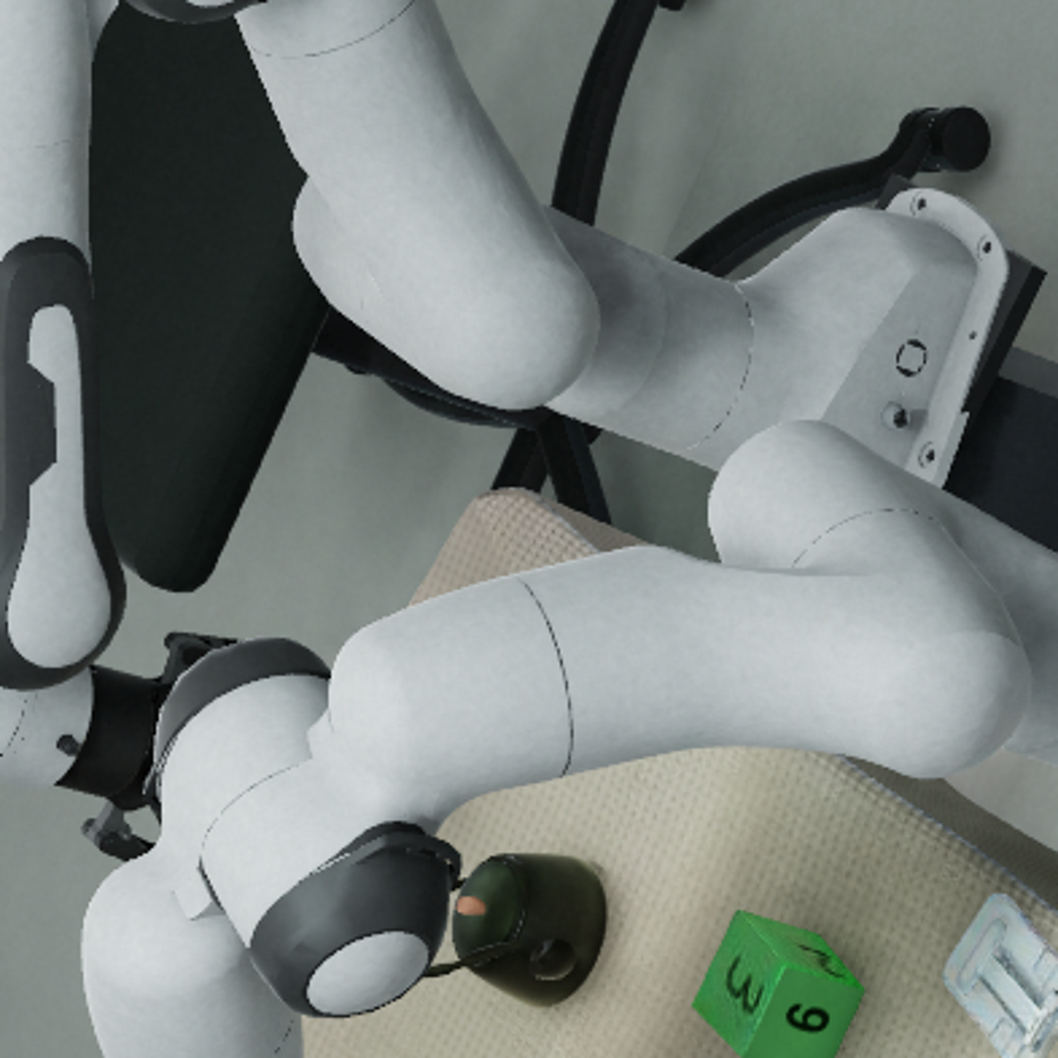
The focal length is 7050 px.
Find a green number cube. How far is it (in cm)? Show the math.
Position in the image: (755, 965)
Opposite edges: (710, 963), (847, 1027)
Size in the image = √((847 − 710)² + (1027 − 963)²) = 151 px
True size ≈ 9.1 cm
Depth = focal length × true size / size in the image = 7050 × 9.1 / 151 = 424.9 cm
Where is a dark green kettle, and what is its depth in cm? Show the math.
Position in the image: (558, 905)
Opposite edges: (504, 992), (546, 853)
Size in the image = √((546 − 504)² + (992 − 853)²) = 145 px
True size ≈ 9.1 cm
Depth = focal length × true size / size in the image = 7050 × 9.1 / 145 = 442.4 cm
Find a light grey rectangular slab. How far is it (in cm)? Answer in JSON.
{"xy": [1018, 970], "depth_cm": 412.2}
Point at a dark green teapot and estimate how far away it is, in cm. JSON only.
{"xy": [496, 887], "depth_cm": 442.9}
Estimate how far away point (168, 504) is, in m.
5.446
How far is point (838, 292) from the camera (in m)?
4.285
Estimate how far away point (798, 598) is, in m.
3.696
